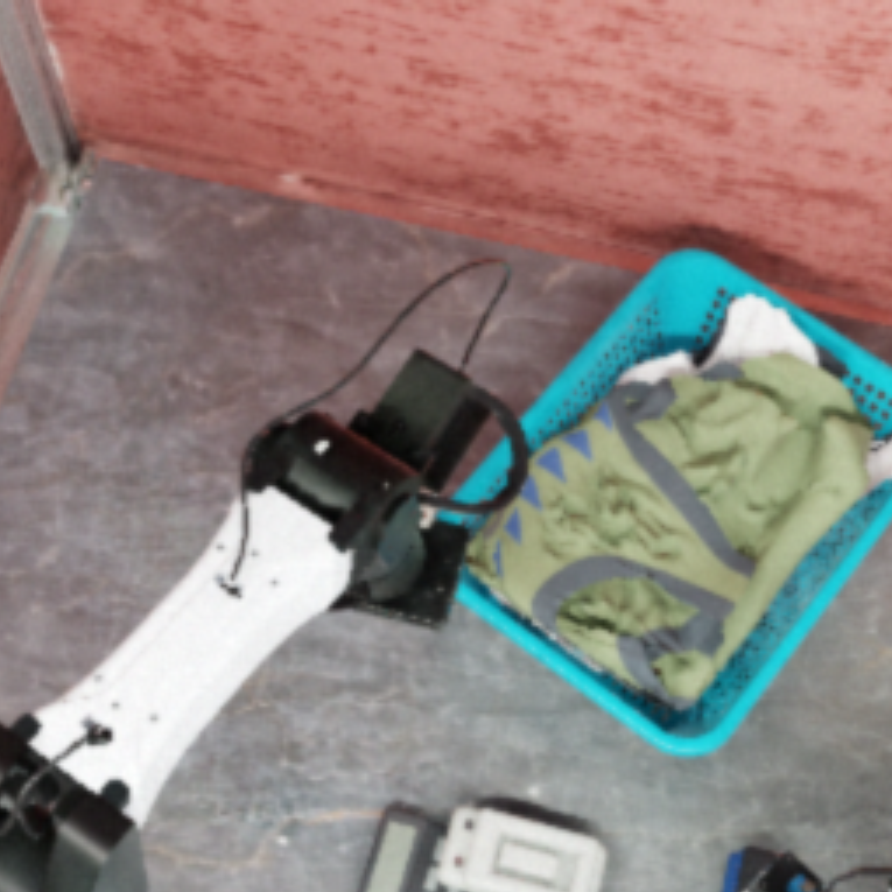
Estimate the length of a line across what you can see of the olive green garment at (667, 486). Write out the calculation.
Real size ≈ 19.9 cm
Edge pixels: (580, 417), (785, 580)
Size in the image = sqrt((785 - 580)^2 + (580 - 417)^2) = 262 px
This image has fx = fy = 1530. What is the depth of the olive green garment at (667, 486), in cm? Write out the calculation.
Distance = focal length * real size / size in the image = 1530 * 19.9 / 262 = 116.2 cm
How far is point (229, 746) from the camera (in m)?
1.162
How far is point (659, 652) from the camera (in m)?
1.083
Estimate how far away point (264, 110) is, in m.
1.301
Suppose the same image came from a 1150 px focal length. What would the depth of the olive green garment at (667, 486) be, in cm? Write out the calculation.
Distance = focal length * real size / size in the image = 1150 * 19.9 / 262 = 87.3 cm
